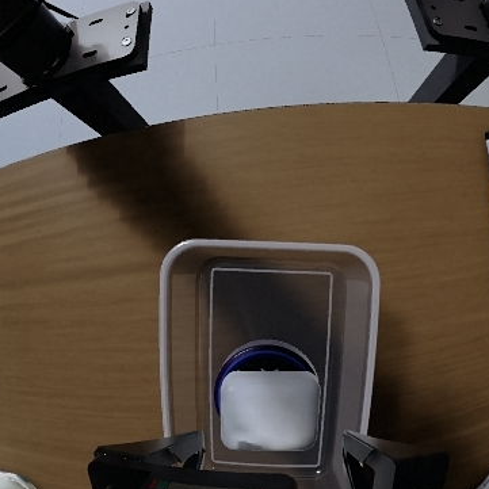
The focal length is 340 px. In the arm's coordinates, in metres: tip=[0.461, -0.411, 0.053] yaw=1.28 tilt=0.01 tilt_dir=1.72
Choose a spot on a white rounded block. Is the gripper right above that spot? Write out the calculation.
White rounded block: at (290, 424)
Going straight down, the gripper lands at: (274, 423)
Gap right in the image ≈ 0.009 m
Gap up in the image ≈ 0.000 m
Image right, in the arm's axes = (cos(yaw), sin(yaw)) = (cos(1.28), sin(1.28)) = (0.287, 0.958)
Image up, in the arm's axes = (-sin(yaw), cos(yaw)) = (-0.958, 0.287)
Move = gap right × image right + gap up × image up = 0.009 × (0.287, 0.958) + 0.000 × (-0.958, 0.287) = (0.003, 0.009) m
Target = tip + move = (0.461, -0.411) + (0.003, 0.009) = (0.464, -0.402) m
Distance to move = √(0.003² + 0.009²) = 0.009 m
Lined up (within 0.02 m)? 0.009 < 0.02, so yes
